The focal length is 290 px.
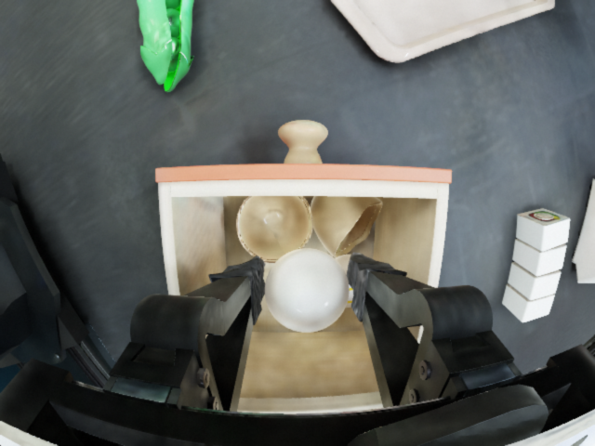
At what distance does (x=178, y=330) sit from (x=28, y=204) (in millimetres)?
273

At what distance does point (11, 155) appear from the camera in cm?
18.3

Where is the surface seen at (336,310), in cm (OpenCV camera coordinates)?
(1.6, 3.6, 11.4)

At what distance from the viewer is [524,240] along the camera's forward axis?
19.1 centimetres

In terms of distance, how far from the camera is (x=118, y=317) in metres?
0.227

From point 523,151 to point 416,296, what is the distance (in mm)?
209

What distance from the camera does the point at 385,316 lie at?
0.109 m

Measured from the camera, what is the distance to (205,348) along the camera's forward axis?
0.066 metres

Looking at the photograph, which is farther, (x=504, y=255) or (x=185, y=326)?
(x=504, y=255)

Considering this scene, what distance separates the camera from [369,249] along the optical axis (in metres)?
0.196

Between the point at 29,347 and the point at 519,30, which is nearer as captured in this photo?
the point at 519,30

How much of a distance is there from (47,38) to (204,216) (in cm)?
24.1

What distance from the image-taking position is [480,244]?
0.680 feet

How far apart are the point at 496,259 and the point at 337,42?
0.216m

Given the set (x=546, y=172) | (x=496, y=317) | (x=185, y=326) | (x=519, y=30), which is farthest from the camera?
(x=496, y=317)

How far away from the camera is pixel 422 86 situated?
0.576ft

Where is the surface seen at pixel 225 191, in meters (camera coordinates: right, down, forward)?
(-0.026, -0.011, 0.102)
